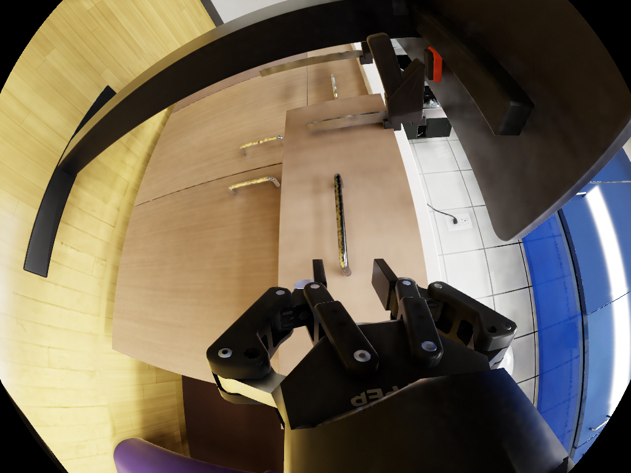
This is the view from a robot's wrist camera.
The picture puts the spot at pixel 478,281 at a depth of 80.3cm.
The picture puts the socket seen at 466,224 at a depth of 89.1cm.
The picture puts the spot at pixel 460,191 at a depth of 95.5cm.
